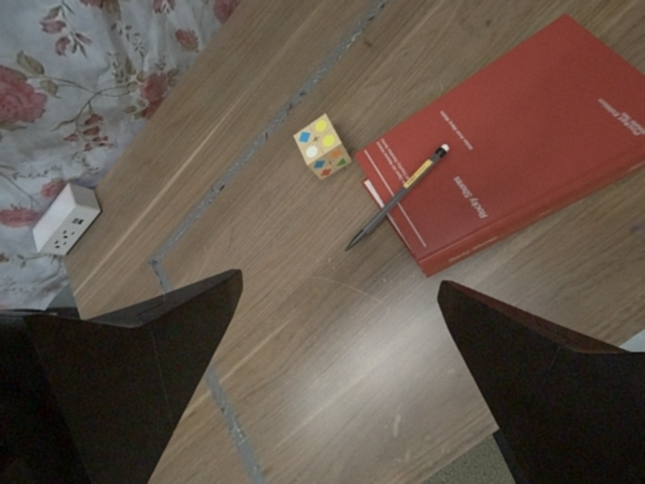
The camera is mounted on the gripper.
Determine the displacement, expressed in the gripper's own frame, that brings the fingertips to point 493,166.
15.4 centimetres right; 4.3 centimetres up; 16.0 centimetres forward
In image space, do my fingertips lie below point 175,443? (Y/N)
N
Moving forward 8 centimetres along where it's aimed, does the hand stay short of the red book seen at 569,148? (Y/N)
Y
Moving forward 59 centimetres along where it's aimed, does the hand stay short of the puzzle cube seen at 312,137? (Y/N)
N
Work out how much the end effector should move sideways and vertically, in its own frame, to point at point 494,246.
16.9 centimetres right; 3.7 centimetres down
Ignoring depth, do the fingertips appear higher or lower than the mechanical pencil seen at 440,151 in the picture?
Lower
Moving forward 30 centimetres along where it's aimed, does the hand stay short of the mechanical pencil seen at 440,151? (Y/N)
N
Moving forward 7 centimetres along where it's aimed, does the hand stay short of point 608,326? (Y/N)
Y
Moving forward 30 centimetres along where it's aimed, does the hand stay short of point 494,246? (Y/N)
N
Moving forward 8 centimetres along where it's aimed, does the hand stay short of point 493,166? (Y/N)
Y
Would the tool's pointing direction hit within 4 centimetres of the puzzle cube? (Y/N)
N
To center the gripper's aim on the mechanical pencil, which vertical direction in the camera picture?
Up
